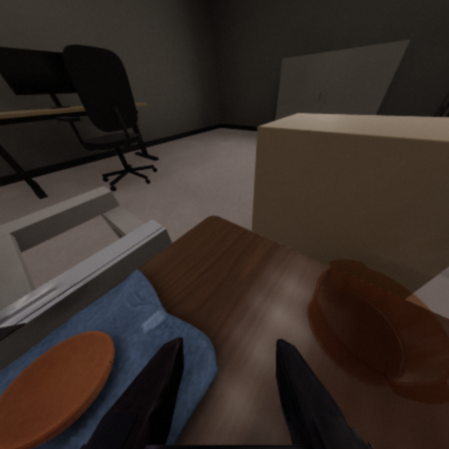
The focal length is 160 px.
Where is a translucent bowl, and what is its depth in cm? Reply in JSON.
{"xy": [345, 310], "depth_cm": 15.7}
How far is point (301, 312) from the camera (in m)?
0.160
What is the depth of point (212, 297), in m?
0.175
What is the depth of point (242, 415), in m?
0.111
